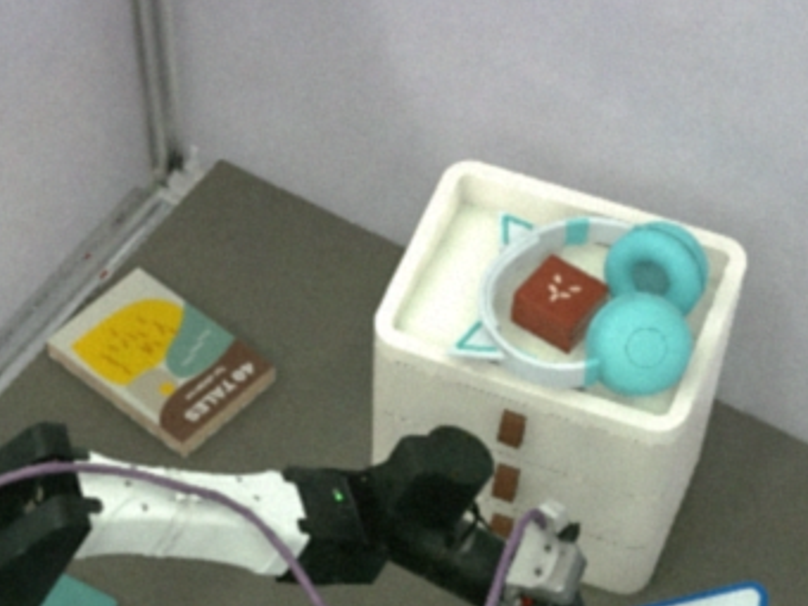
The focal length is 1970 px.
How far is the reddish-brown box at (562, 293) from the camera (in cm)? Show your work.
Real size ≈ 6.6 cm
Edges: (538, 337), (577, 268)
Size in pixels = √((577 − 538)² + (337 − 268)²) = 79 px
Distance from the camera = focal length × real size ÷ size in pixels = 1970 × 6.6 ÷ 79 = 164.6 cm
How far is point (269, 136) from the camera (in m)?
2.038
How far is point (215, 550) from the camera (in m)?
1.413
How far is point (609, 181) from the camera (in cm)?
179.3
